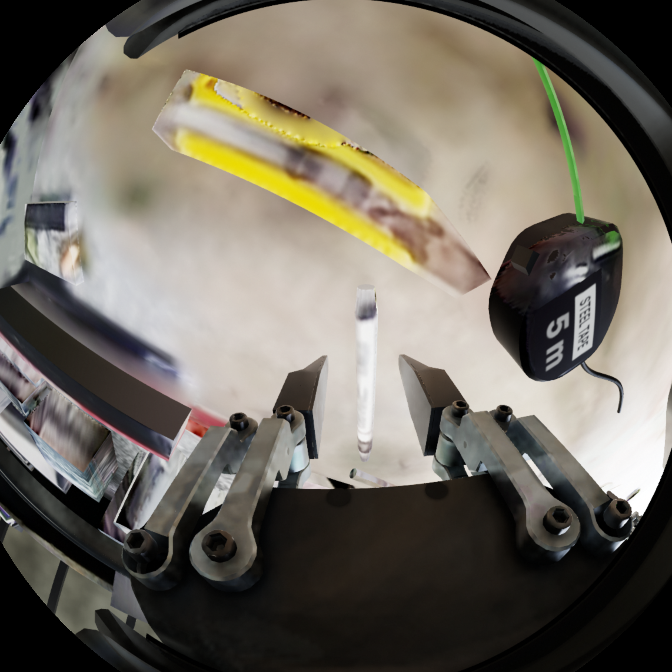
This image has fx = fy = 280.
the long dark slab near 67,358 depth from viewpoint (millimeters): 124
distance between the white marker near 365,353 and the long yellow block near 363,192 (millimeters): 74
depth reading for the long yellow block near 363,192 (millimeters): 98
